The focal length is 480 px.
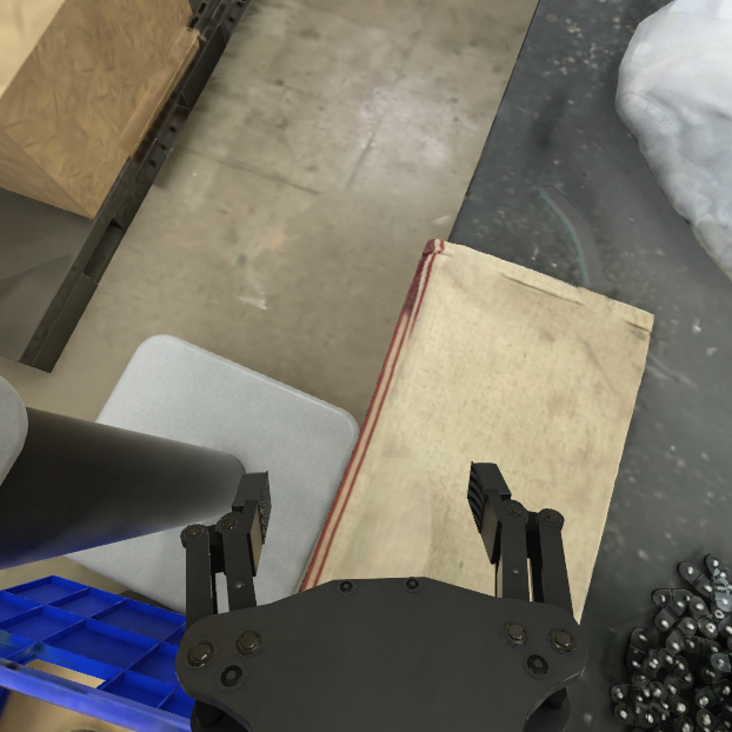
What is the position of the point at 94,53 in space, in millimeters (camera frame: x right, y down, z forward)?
(-596, -687, 1056)

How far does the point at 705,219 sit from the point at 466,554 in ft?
0.834

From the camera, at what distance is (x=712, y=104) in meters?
0.303

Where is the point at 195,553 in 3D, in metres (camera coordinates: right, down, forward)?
(-0.047, 0.052, 0.134)

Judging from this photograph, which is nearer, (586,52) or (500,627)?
(500,627)

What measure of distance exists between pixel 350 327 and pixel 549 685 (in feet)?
3.998

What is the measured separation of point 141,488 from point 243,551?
1.385 ft

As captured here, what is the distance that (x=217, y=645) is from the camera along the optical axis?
0.347ft

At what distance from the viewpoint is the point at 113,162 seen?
4.017 ft

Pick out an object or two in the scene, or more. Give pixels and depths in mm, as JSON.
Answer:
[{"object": "small dark connector", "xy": [718, 660], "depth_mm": 261}]

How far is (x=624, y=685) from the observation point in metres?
0.269

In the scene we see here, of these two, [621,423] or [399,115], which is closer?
[621,423]

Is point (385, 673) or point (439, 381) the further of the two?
point (439, 381)

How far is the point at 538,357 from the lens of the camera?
31.2 centimetres

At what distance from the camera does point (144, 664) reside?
0.671m

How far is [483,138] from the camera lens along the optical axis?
144.9 cm

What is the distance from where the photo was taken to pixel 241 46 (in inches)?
59.94

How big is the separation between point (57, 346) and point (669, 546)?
1381 mm
